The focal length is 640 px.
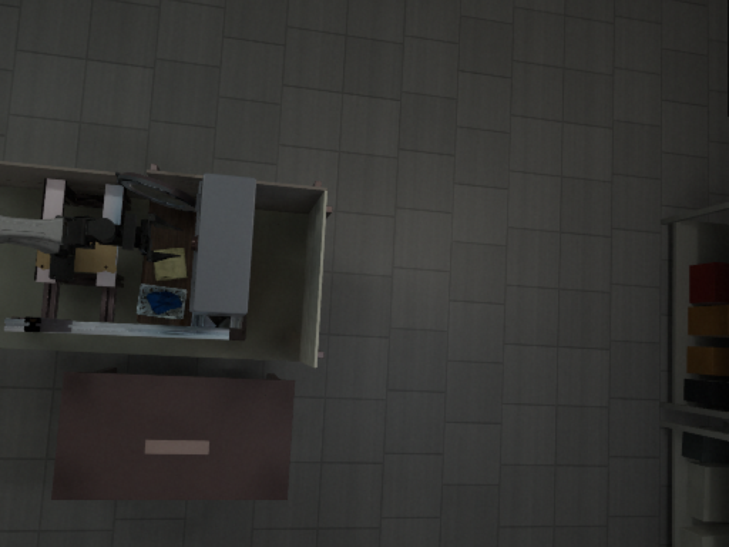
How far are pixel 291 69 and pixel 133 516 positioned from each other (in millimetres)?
2237

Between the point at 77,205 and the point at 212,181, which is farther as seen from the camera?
the point at 77,205

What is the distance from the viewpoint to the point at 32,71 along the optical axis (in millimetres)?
2939

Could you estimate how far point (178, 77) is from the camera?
3076mm

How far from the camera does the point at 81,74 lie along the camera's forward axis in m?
2.984

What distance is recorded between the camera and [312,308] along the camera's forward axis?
2.080 meters

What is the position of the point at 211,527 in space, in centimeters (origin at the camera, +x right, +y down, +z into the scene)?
(-70.0, 116.3, 292.5)

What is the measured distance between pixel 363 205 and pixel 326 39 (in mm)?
872

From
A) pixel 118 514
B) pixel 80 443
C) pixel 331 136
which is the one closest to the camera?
pixel 80 443

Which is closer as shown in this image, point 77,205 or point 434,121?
point 77,205

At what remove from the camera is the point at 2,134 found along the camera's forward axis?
288.8 centimetres

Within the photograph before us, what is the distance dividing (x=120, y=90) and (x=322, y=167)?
101.4cm

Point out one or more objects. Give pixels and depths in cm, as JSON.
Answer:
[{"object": "white plastic basket", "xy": [181, 292], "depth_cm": 211.6}, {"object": "washing machine door", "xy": [150, 185], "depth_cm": 183.5}]

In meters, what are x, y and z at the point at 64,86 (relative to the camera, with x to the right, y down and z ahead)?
(-1.389, -0.868, 2.963)

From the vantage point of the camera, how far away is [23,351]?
282.7cm

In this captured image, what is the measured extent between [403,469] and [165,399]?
1.366 meters

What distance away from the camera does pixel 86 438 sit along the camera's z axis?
217.1cm

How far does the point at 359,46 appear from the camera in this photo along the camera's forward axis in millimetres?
3282
